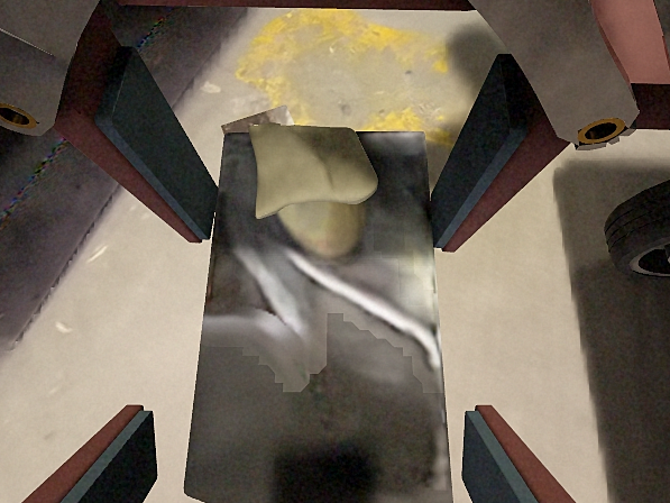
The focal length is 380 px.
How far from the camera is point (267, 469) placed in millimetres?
103

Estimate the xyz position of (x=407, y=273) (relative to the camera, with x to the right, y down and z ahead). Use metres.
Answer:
(0.023, 0.007, 0.120)

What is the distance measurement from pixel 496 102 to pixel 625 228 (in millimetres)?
330

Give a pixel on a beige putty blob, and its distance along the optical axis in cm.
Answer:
(283,163), 12.4 cm

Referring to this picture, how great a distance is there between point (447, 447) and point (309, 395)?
0.131 feet

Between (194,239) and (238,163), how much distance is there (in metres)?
0.032

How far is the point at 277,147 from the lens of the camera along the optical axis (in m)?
0.125

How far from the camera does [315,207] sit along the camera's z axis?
122 millimetres

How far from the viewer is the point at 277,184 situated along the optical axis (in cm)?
12.2

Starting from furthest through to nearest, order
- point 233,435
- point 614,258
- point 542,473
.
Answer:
1. point 614,258
2. point 233,435
3. point 542,473

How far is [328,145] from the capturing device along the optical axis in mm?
124

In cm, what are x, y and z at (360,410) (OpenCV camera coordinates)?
(0.7, 4.5, 10.8)

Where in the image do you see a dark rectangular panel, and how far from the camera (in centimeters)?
[343,334], 11.4 centimeters

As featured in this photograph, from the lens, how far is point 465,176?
0.092 metres

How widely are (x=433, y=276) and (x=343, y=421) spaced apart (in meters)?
0.050

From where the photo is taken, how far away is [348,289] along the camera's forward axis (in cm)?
11.8

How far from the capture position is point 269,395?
0.357ft

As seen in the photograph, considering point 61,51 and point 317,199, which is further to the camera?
point 317,199
